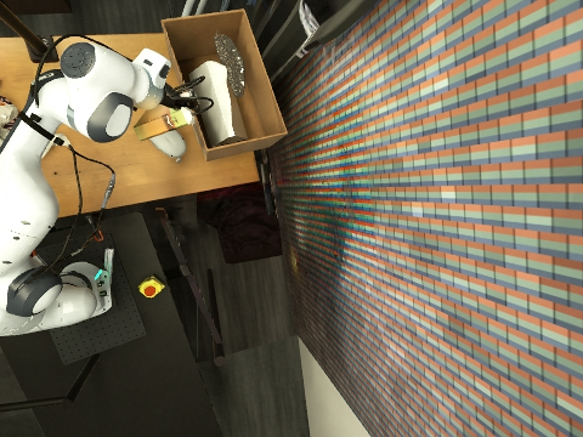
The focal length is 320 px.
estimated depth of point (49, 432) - 1.40 m
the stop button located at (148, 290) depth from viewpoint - 1.33 m
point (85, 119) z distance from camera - 0.65 m
